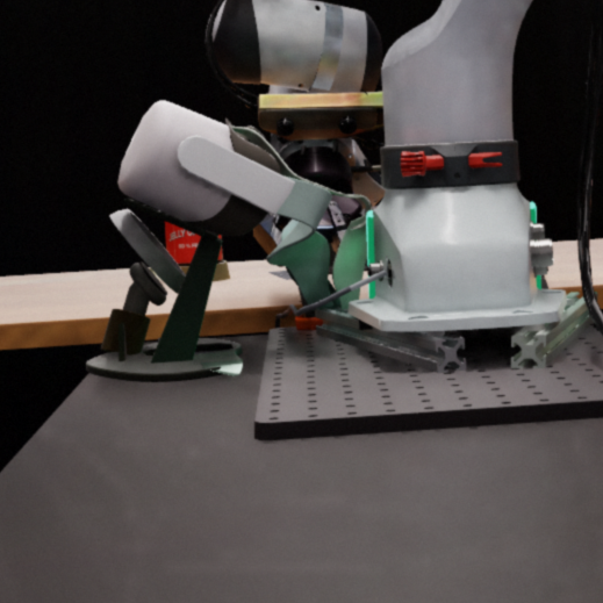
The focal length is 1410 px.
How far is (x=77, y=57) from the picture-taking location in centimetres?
230.7

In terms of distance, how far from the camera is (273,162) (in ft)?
3.871

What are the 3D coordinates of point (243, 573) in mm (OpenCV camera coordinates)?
(-25, 121, 649)

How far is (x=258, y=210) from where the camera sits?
3.868 ft

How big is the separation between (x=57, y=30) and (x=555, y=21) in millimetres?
828

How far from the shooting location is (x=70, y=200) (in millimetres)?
2355

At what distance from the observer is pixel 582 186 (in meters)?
1.131

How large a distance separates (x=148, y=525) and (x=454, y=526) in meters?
0.159

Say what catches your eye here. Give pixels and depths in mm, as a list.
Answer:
- white vr headset [243, 166]: 1160 mm
- vr hand controller [150, 289]: 1302 mm

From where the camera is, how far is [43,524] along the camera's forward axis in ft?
2.488

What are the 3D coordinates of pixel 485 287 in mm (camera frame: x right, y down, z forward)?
(141, -11, 1079)

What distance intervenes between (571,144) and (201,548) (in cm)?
180.8

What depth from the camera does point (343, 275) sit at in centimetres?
125.6

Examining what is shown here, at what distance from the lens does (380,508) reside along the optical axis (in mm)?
741
